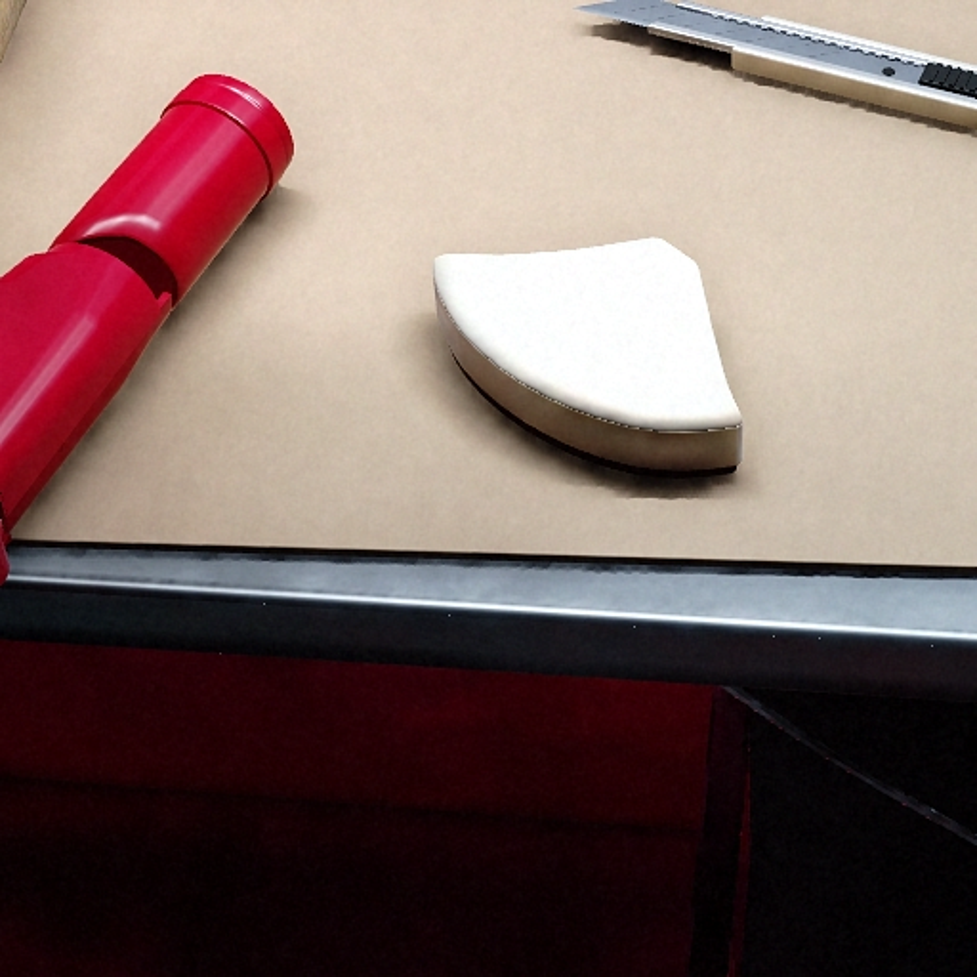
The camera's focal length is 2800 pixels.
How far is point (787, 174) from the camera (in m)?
0.570
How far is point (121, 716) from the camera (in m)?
1.398
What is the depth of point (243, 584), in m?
0.512
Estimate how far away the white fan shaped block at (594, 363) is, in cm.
53.8
